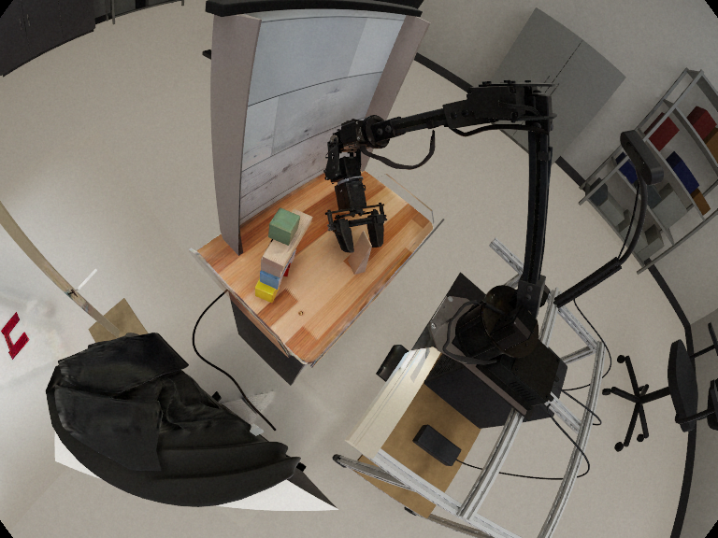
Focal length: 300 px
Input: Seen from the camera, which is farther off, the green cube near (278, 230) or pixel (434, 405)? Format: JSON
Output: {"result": "pixel (434, 405)"}
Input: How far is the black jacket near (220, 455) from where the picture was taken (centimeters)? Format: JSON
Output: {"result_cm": 30.6}
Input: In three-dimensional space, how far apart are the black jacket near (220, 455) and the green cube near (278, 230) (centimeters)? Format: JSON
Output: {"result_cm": 29.9}
